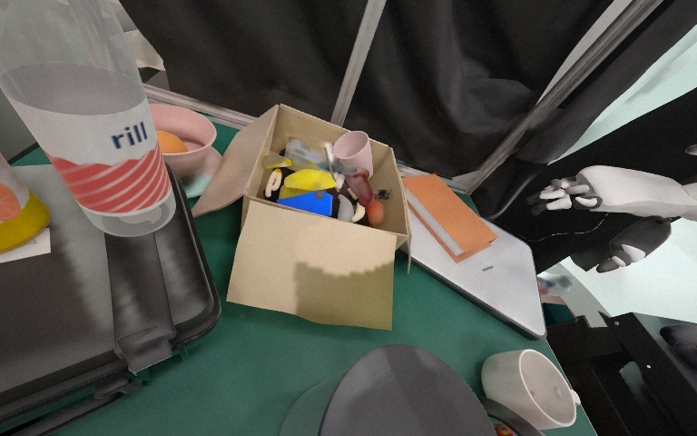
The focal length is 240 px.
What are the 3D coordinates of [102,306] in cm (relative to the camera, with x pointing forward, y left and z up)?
(18.1, 19.0, -6.8)

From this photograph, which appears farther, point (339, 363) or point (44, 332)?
point (339, 363)

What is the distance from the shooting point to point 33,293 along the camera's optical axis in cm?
17.3

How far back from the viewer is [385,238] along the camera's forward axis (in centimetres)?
34.7

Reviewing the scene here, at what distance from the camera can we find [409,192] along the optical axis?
1.950ft

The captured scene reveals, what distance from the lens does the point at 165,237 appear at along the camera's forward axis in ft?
0.751

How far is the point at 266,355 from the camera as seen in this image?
0.301 metres

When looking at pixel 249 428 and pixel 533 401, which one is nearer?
pixel 249 428

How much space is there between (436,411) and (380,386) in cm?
4.2

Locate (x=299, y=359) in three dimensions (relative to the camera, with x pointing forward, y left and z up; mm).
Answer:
(311, 65, -187)

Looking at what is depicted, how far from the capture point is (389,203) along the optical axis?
0.462 meters

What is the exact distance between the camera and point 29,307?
0.168 m

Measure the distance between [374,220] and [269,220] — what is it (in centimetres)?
21.9

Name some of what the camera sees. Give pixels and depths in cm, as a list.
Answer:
- orange book (429, 198): 58.9 cm
- open brown cardboard box (307, 274): 30.1 cm
- dark red toy (356, 173): 45.7 cm
- silver laptop (480, 282): 49.4 cm

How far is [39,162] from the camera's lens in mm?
354

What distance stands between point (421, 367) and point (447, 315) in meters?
0.304

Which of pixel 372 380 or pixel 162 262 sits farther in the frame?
pixel 162 262

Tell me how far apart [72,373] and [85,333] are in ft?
0.081
